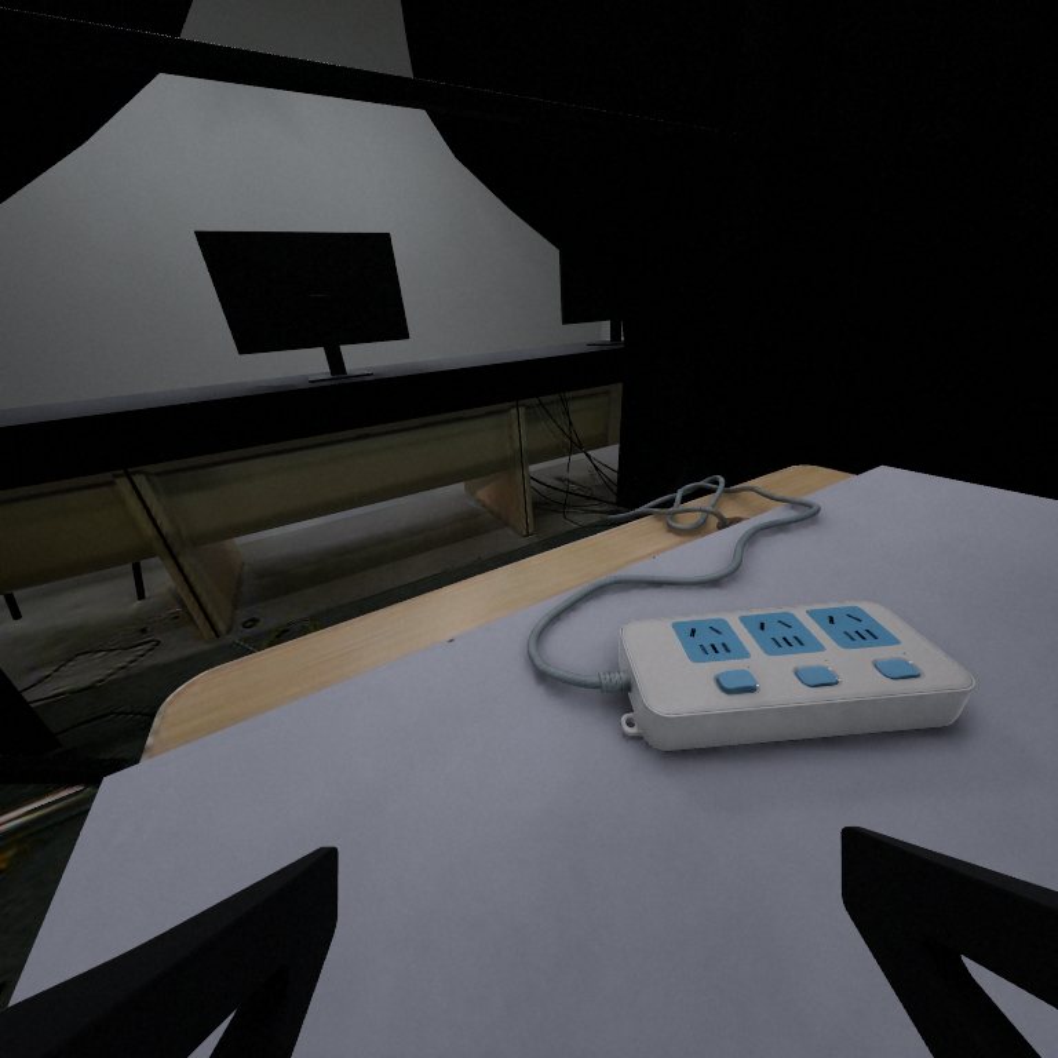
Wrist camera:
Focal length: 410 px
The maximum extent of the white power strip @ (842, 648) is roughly eighteen centimetres.
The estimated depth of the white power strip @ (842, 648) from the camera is twenty-three centimetres.
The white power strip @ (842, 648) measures eight centimetres across.
